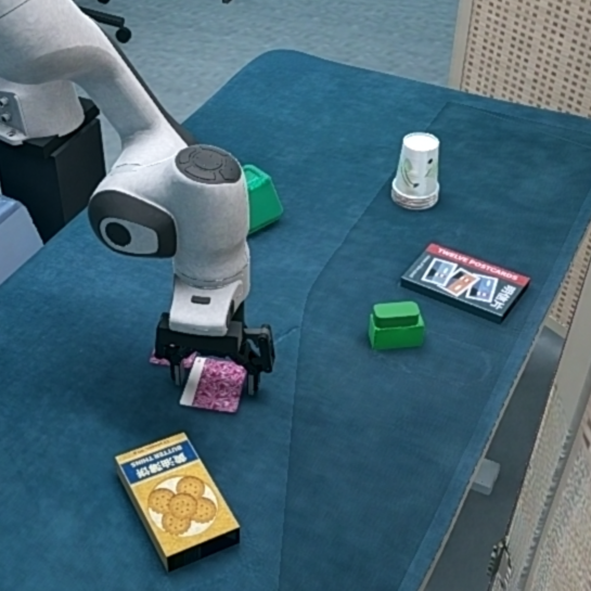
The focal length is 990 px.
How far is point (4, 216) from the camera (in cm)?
166.7
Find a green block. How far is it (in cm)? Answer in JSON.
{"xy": [400, 321], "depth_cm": 127.9}
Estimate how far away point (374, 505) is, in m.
1.112
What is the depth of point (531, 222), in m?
1.505
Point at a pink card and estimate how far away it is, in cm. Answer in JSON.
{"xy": [216, 395], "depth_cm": 124.8}
